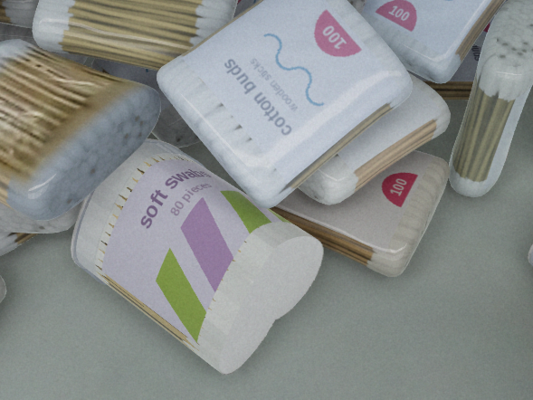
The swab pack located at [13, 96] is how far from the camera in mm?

226

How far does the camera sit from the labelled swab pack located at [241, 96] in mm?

225

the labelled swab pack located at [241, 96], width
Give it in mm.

74

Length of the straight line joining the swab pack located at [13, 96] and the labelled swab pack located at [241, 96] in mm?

81

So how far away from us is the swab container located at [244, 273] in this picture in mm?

208

